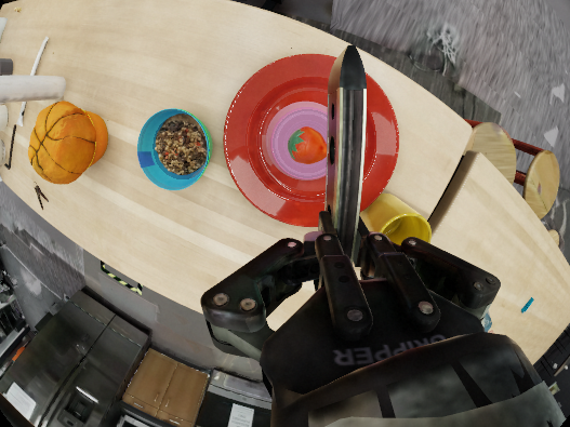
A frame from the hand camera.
Depth of the bowl at (151, 161) from the viewer? 340 mm
Need depth of the orange ball at (67, 131) from the camera. 239 mm
What's the depth of the white roll at (45, 85) in this frame? 257 mm
Which would the camera see as farther away: the small red toy strawberry at (299, 147) or point (530, 200)? point (530, 200)
In terms of distance from the camera, does point (299, 18) exceed point (255, 328)? (yes/no) yes
